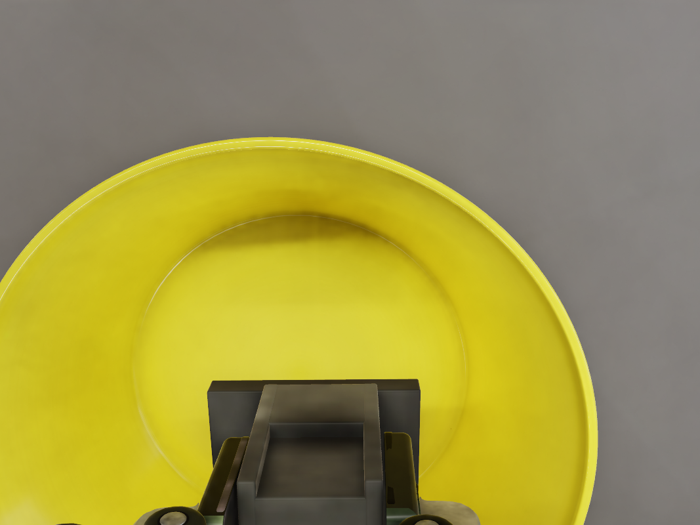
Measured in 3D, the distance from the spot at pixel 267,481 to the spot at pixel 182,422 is 119 millimetres.
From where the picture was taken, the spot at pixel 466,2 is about 248 millimetres away.
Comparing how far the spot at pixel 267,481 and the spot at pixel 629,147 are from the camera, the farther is the spot at pixel 629,147.
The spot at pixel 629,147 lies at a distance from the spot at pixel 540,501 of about 120 millimetres.
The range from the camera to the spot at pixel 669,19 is 248 millimetres.
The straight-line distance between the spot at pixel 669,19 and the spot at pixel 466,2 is 66 millimetres.
